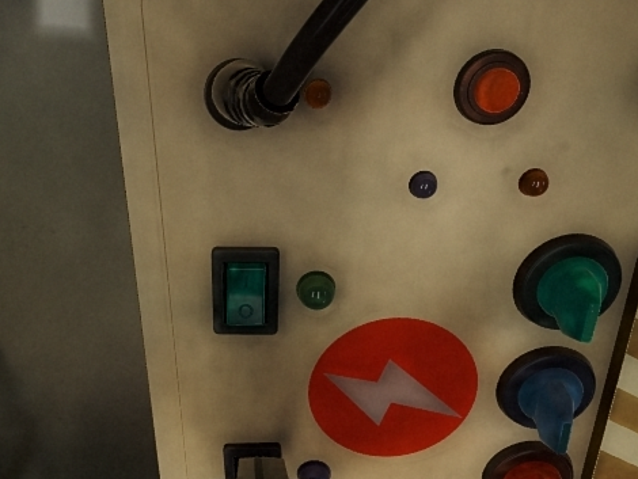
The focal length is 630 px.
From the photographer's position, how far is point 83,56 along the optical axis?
83.3 cm

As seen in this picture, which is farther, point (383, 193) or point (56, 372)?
point (56, 372)

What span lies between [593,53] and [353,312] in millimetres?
69

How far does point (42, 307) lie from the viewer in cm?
96.4

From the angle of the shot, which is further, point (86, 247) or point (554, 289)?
point (86, 247)

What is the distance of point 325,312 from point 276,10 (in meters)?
0.064

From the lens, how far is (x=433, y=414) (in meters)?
0.156

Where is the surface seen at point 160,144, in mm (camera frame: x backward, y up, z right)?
(-125, 19, -32)

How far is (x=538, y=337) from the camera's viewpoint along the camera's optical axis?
150 millimetres

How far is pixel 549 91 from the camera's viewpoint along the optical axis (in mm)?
129

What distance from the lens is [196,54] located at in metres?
0.120

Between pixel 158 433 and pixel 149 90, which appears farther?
pixel 158 433

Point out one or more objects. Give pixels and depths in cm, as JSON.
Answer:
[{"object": "busy board lead plug", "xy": [234, 82], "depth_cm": 10.0}]

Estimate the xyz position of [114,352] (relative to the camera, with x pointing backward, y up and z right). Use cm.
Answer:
(-100.5, -18.6, -33.9)

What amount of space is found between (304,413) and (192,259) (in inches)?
1.91

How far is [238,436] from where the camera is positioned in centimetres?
15.4

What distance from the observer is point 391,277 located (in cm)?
14.1
